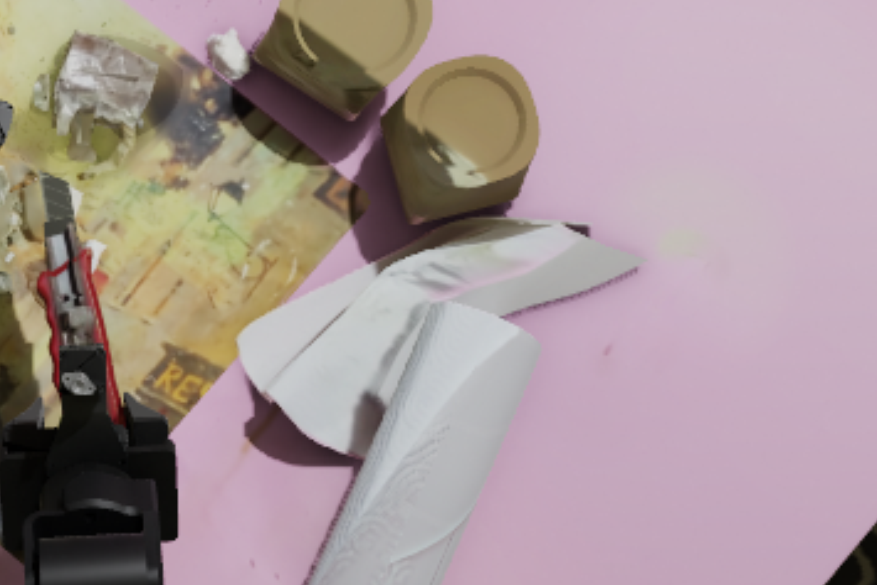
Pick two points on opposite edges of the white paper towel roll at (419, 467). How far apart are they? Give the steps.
Real size ≈ 7.3 cm
Opposite edges: (370, 446), (479, 494)
Size in the image = √((479 − 370)² + (494 − 446)²) = 119 px
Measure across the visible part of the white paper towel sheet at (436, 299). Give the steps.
Real size ≈ 21.8 cm
Opposite edges: (282, 408), (551, 219)
Size in the image = √((551 − 282)² + (408 − 219)²) = 329 px
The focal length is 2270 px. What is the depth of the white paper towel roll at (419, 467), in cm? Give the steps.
Depth = focal length × real size / size in the image = 2270 × 7.3 / 119 = 139.3 cm
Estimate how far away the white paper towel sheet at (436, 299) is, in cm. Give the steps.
Depth = focal length × real size / size in the image = 2270 × 21.8 / 329 = 150.4 cm
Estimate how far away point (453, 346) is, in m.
1.413
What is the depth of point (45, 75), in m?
1.478
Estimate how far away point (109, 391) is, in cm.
138.3
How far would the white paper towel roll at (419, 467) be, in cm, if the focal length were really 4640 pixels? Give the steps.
Depth = focal length × real size / size in the image = 4640 × 7.3 / 119 = 284.6 cm
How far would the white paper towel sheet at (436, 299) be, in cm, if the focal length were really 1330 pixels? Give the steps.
Depth = focal length × real size / size in the image = 1330 × 21.8 / 329 = 88.1 cm
